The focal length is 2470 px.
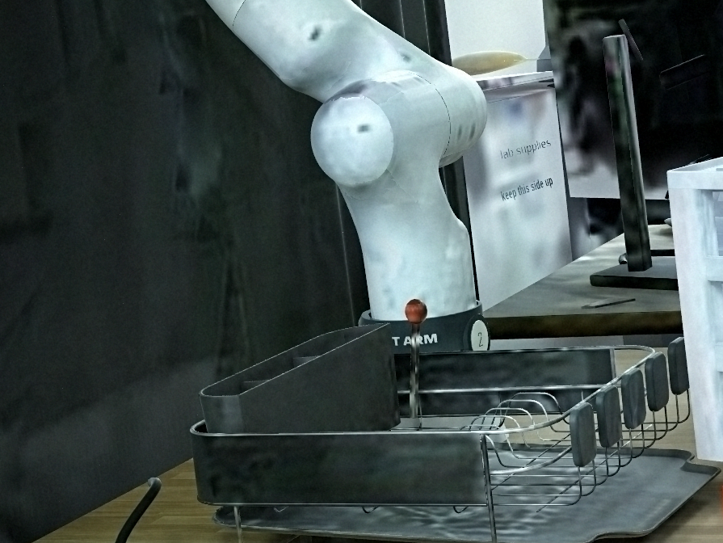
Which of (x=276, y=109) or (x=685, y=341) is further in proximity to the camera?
(x=276, y=109)

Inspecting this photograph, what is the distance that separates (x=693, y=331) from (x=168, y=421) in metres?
0.781

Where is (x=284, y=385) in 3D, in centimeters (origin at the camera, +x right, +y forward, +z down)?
(-6.9, 221.6, 10.2)

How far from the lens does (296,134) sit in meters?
3.001

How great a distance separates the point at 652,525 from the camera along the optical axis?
6.850 ft

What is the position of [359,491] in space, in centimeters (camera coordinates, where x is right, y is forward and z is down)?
(-0.2, 210.1, 18.7)

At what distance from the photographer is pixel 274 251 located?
2933mm

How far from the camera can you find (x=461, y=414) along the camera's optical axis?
2.398 metres

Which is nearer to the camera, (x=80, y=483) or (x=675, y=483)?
(x=675, y=483)

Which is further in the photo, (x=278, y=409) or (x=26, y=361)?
(x=26, y=361)

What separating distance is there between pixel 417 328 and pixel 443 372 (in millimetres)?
56

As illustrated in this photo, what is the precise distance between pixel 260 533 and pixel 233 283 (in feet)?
1.984

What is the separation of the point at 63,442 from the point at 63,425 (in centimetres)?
1.7

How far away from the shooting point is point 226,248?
2.837 meters

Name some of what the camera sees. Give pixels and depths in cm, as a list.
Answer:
- black dish rack [416,457]: 207.0 cm

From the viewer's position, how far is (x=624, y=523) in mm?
2101

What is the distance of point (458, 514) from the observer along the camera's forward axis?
2168 mm

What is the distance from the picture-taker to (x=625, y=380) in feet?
6.977
